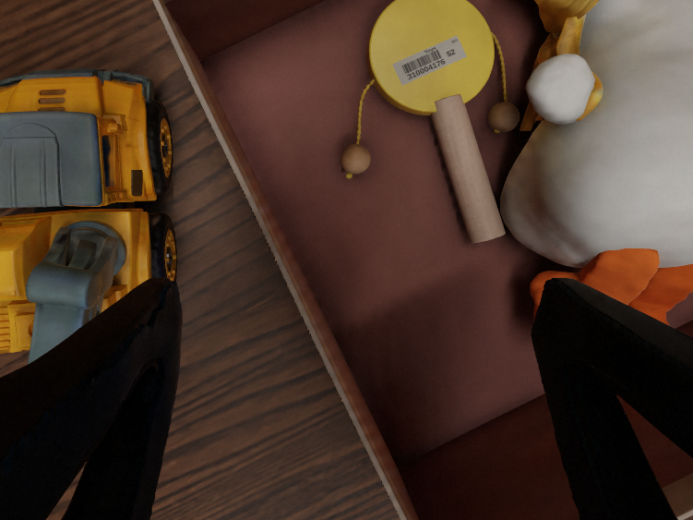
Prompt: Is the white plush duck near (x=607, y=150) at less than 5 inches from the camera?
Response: No

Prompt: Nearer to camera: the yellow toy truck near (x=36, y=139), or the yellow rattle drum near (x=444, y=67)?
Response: The yellow toy truck

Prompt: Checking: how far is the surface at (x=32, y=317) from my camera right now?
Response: 7.2 inches

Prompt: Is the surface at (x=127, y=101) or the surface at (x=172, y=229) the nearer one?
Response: The surface at (x=127, y=101)

